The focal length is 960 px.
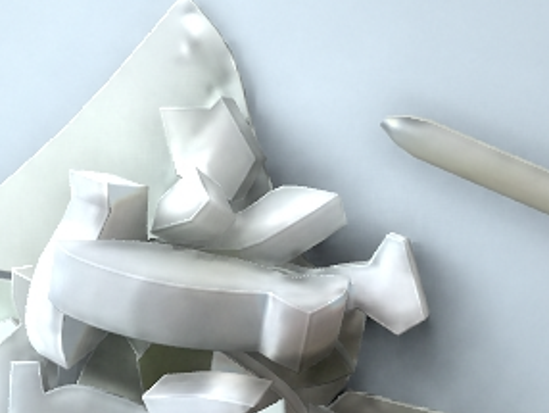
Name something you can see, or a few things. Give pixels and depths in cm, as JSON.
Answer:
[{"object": "white foam offcut", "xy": [256, 306], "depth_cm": 19.4}]

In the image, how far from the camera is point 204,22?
226mm

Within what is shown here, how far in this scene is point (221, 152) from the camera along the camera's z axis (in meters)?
0.212

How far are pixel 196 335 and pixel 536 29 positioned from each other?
0.102 metres

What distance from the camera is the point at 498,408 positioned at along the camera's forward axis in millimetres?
220

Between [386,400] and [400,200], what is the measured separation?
0.045 m

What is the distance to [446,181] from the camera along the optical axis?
22.1 cm

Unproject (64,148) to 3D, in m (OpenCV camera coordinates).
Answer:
(-0.051, -0.014, 0.231)

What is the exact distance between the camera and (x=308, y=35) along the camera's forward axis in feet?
0.737

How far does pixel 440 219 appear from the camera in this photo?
0.725ft

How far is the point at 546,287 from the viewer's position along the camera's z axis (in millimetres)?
218

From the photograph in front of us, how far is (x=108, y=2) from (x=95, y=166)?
0.040 m

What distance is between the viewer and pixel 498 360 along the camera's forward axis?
0.220 m

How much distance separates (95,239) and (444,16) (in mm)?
93

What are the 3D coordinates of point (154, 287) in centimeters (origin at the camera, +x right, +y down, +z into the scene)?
(-2.3, 1.6, 18.7)
